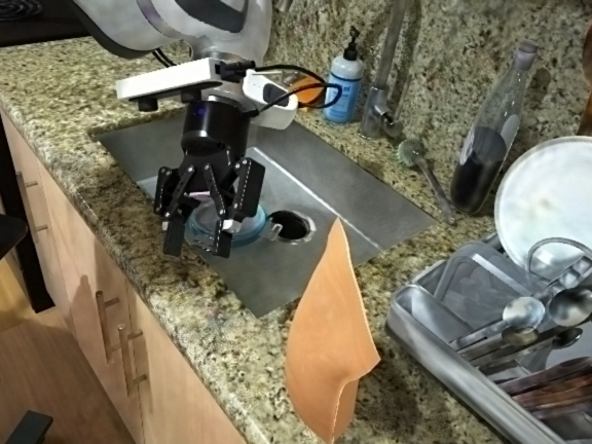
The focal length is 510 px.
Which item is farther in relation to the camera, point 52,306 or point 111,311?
point 52,306

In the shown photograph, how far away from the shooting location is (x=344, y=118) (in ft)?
3.425

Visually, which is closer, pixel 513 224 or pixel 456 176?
pixel 513 224

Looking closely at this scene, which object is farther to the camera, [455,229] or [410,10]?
[410,10]

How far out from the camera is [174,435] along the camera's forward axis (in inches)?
35.84

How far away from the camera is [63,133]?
89.3 cm

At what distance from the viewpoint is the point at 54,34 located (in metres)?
1.177

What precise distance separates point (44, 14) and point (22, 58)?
234 millimetres

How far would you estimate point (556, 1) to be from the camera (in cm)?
73.1

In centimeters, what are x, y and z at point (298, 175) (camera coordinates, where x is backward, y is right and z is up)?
(-113.1, 0.6, 10.4)

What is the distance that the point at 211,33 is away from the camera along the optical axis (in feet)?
1.809

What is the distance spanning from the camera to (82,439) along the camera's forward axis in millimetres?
1334

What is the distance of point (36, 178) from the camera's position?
3.622ft

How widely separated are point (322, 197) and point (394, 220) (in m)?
0.197

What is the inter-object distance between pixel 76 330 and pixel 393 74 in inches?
41.07

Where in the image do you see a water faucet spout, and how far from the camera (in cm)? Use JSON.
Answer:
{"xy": [391, 34], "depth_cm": 89.6}

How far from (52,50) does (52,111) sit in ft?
0.915

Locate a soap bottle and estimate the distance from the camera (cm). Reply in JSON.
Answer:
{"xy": [343, 69], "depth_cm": 97.8}

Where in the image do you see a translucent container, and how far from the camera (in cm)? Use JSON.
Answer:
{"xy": [477, 282], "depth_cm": 53.2}

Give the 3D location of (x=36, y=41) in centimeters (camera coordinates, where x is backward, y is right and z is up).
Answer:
(-115.7, -58.9, 41.0)
